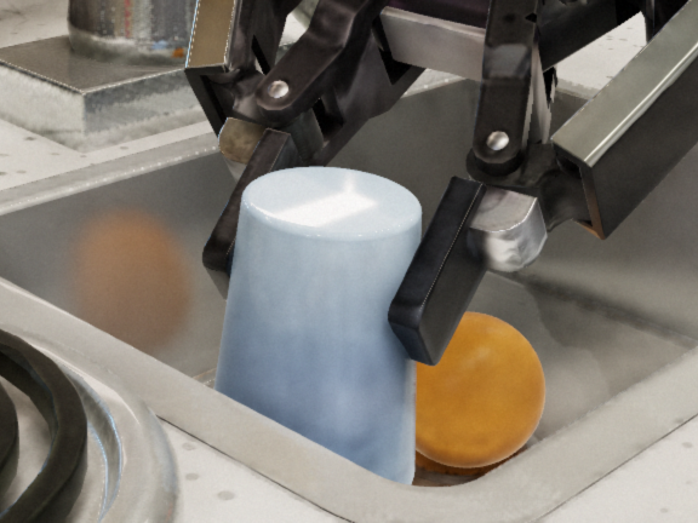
What's the distance to point (578, 235) from the camera position?
A: 50.0 centimetres B: 87.3 centimetres
-> A
What's the distance to point (303, 62) from the camera position?
A: 20.1 centimetres B: 58.3 centimetres C: 11.8 centimetres D: 34.2 centimetres
-> D
What's the distance to point (97, 131) from the camera position?
A: 428.6 centimetres B: 91.5 centimetres C: 198.0 centimetres D: 42.2 centimetres
-> D
What's the distance to point (234, 223) from the camera position?
A: 52.6 centimetres B: 20.4 centimetres C: 32.7 centimetres
-> C
